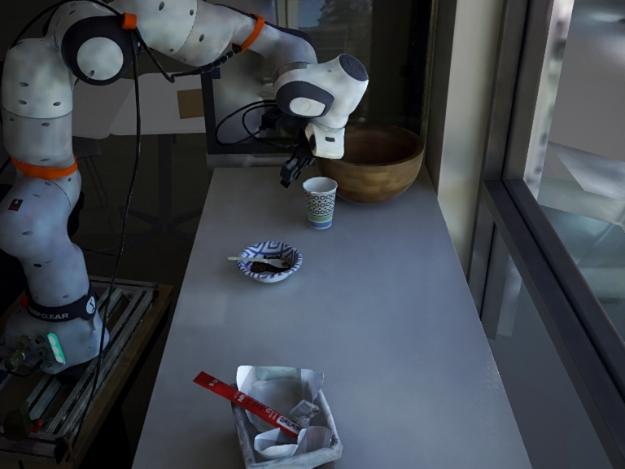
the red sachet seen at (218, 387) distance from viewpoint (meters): 1.08
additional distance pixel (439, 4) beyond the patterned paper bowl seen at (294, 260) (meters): 0.26
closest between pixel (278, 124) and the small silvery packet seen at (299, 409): small silvery packet seen at (299, 409)
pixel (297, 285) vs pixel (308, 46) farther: pixel (297, 285)
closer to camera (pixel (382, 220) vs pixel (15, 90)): pixel (15, 90)
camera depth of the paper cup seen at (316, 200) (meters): 1.65
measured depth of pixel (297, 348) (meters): 1.31
